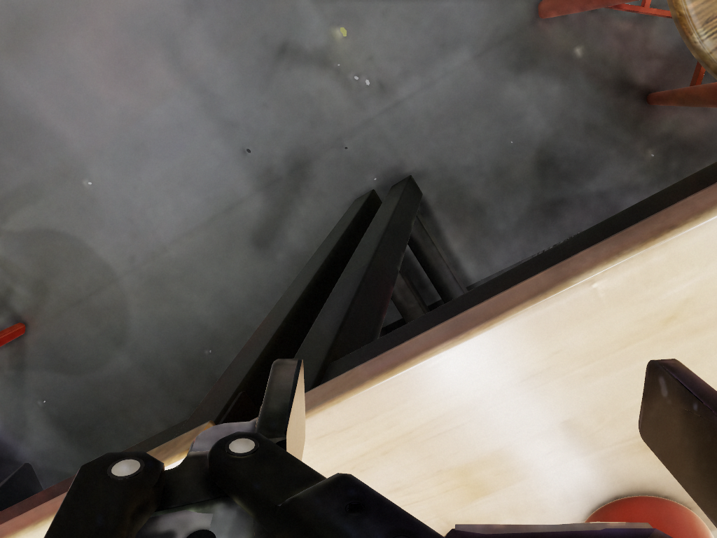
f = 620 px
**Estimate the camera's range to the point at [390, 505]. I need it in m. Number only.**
0.086

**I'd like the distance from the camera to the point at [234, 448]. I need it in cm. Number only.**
10.7

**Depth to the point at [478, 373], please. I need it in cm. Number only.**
36.2

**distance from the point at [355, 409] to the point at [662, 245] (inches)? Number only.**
7.7

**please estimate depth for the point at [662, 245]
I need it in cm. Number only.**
32.2

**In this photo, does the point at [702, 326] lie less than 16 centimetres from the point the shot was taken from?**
no

